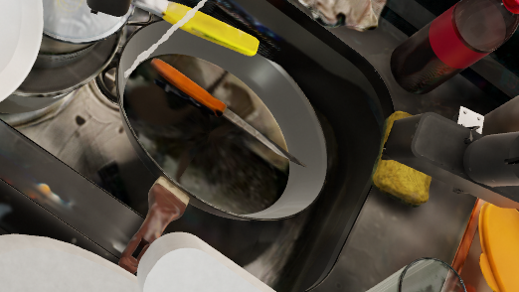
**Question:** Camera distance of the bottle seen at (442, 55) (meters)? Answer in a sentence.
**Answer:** Seen from the camera, the bottle seen at (442, 55) lies at a depth of 1.70 metres.

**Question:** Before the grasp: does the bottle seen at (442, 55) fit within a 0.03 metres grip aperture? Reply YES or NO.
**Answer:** NO

